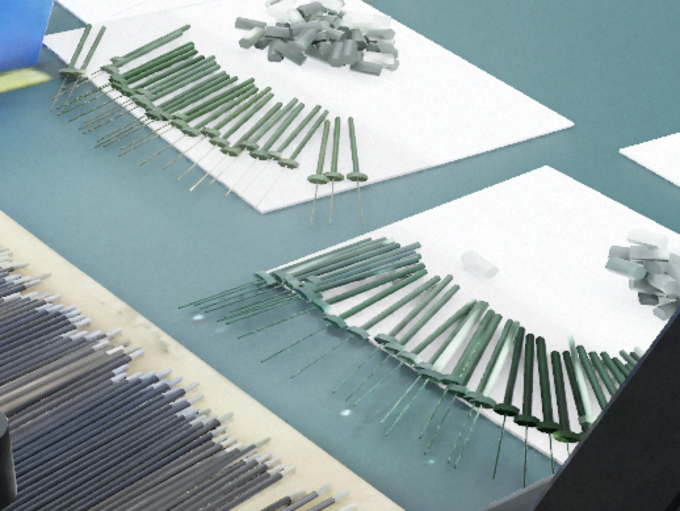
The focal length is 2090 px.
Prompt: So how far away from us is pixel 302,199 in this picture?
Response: 121.2 cm

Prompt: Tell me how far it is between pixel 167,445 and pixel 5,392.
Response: 8.7 cm

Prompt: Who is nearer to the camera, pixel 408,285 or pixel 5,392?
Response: pixel 5,392

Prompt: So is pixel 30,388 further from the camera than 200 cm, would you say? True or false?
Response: false

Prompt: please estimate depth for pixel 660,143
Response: 132.7 cm

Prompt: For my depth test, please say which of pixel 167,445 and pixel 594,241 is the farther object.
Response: pixel 594,241

